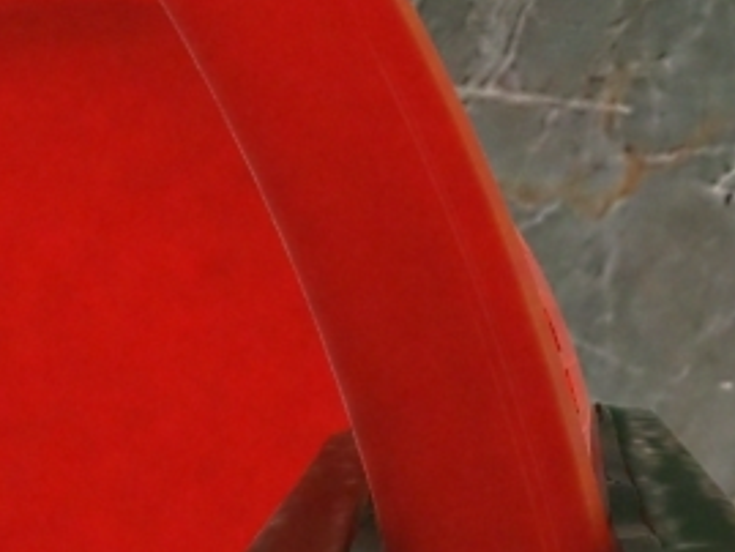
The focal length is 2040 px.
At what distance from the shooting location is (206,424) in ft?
1.152

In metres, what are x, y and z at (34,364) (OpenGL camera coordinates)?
(-0.058, -0.016, -0.360)

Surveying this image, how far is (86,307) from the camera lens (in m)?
0.357

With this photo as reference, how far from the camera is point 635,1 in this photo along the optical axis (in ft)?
1.325

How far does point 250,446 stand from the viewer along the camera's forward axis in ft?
1.145

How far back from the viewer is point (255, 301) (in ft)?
1.143

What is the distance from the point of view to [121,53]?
13.95 inches

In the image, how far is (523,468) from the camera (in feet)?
0.373

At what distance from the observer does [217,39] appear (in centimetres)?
11.8

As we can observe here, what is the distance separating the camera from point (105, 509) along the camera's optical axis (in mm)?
357
